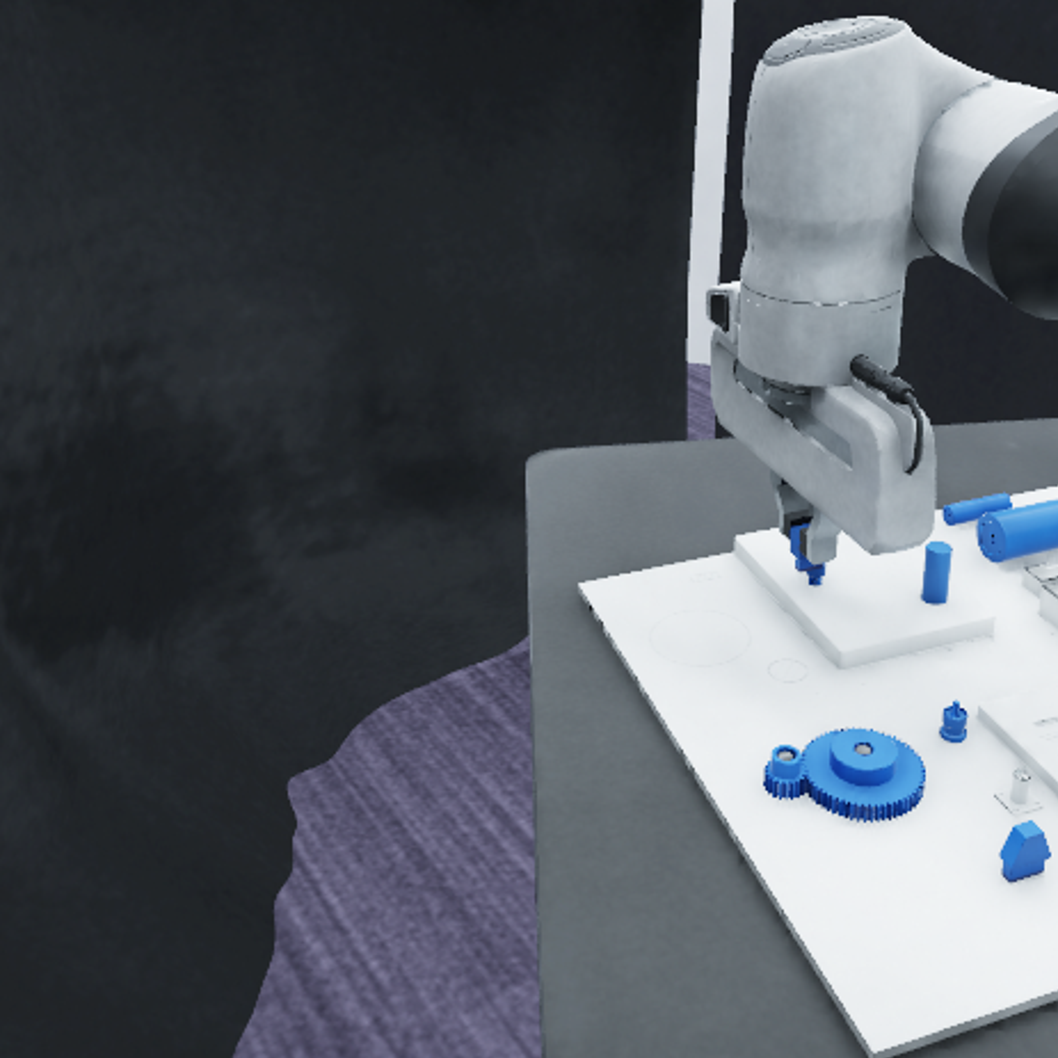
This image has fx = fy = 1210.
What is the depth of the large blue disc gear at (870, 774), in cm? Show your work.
Physical size: about 5.9 cm
Edges: (807, 774), (925, 774)
Size in pixels = 925 - 807 = 118 px
Depth = focal length * physical size / size in pixels = 1210 * 5.9 / 118 = 60.5 cm
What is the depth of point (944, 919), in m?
0.533
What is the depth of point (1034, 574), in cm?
77.1
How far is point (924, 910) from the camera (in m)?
0.538
